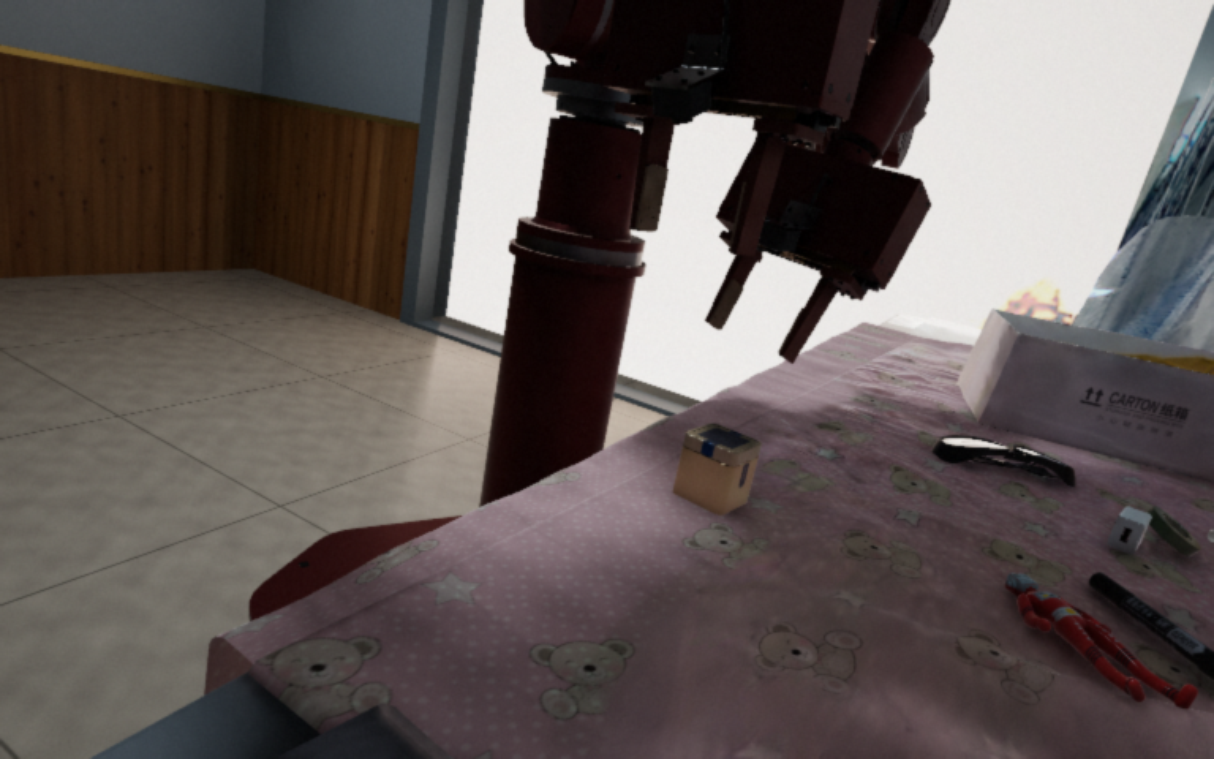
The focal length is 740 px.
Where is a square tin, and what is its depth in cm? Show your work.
Position in the image: (718, 489)
Edges: (676, 472), (750, 489)
Size in the image = √((750 - 676)² + (489 - 472)²) = 76 px
Actual size ≈ 6.0 cm
Depth = focal length · actual size / size in the image = 740 · 6.0 / 76 = 58.4 cm
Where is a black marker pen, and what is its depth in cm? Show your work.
Position in the image: (1175, 639)
Edges: (1122, 599), (1201, 656)
Size in the image = √((1201 - 1122)² + (656 - 599)²) = 97 px
Actual size ≈ 6.4 cm
Depth = focal length · actual size / size in the image = 740 · 6.4 / 97 = 48.8 cm
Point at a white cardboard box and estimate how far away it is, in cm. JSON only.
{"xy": [1108, 396], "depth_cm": 90.9}
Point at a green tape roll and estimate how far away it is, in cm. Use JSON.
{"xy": [1159, 524], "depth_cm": 64.7}
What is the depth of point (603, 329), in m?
0.748
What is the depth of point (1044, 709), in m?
0.395
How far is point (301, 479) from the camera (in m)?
1.655
